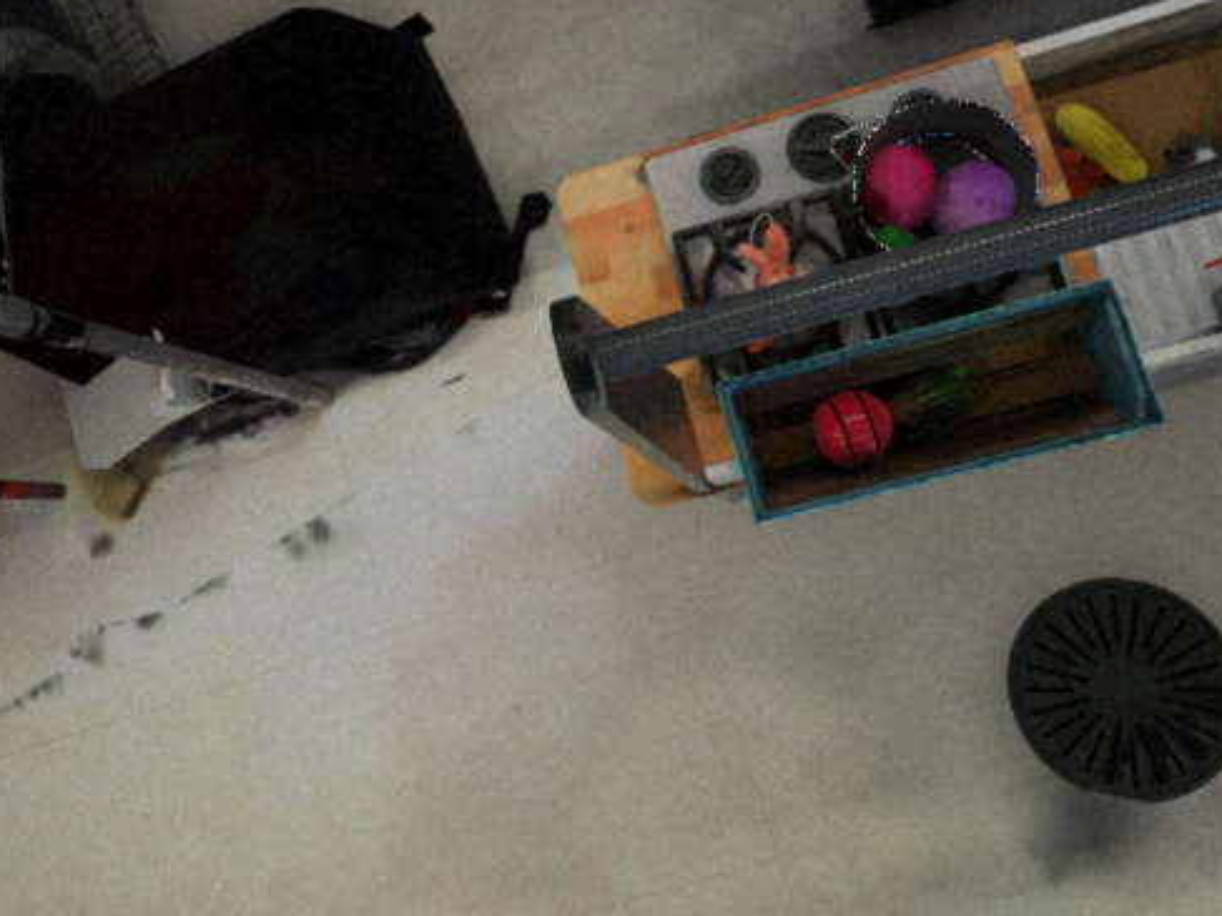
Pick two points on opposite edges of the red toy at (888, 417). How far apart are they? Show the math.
True span ≈ 10.2 cm
Edges: (816, 437), (965, 397)
Span in the image = √((965 - 816)² + (437 - 397)²) = 154 px
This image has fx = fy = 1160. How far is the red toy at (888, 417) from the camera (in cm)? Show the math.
Distance = focal length · true span / span in the image = 1160 · 10.2 / 154 = 76.8 cm
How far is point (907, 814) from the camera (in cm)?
139.0
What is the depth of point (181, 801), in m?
1.601
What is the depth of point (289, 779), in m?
1.571
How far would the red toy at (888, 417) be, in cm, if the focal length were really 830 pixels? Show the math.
Distance = focal length · true span / span in the image = 830 · 10.2 / 154 = 55.0 cm
